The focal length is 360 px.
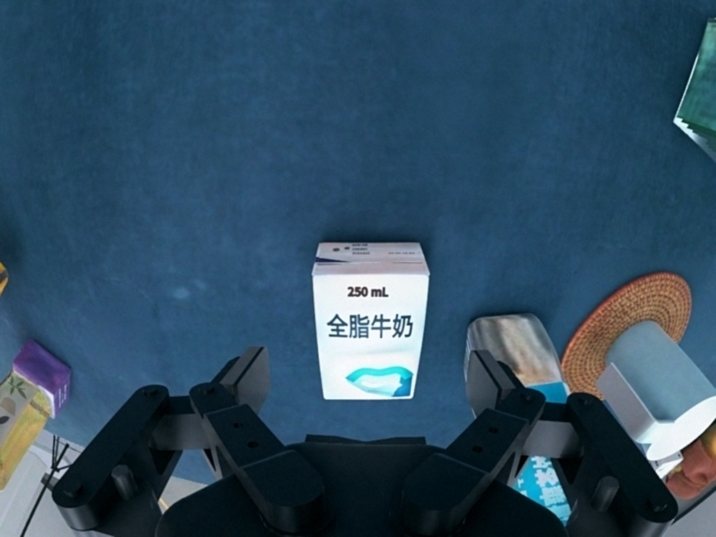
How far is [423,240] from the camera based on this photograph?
22.8 cm

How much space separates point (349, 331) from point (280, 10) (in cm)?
18.7

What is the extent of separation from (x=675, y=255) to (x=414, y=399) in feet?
0.871

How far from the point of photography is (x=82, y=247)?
0.778 ft

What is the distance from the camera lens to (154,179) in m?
0.210

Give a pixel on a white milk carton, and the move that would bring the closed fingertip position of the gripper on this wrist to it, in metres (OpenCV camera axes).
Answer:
(381, 315), offset (0.009, -0.015, 0.053)

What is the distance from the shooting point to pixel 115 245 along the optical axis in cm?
23.6

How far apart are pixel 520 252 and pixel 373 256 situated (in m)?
0.103

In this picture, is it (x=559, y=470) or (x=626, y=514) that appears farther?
(x=559, y=470)

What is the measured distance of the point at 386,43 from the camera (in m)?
0.168

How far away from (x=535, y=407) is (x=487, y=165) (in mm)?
151

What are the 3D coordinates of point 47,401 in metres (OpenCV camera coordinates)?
(-0.364, 0.156, 0.296)

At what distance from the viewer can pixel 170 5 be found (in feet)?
0.501

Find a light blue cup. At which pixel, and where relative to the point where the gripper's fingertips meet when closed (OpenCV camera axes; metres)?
(673, 384), offset (0.232, 0.045, 0.036)

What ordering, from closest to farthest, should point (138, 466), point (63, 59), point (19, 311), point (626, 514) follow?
point (626, 514) → point (138, 466) → point (63, 59) → point (19, 311)

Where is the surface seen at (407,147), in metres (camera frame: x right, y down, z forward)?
(0.028, -0.069, 0.198)

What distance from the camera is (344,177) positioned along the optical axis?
209 millimetres

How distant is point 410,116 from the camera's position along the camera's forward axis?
0.620ft

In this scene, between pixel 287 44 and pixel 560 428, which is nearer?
pixel 560 428
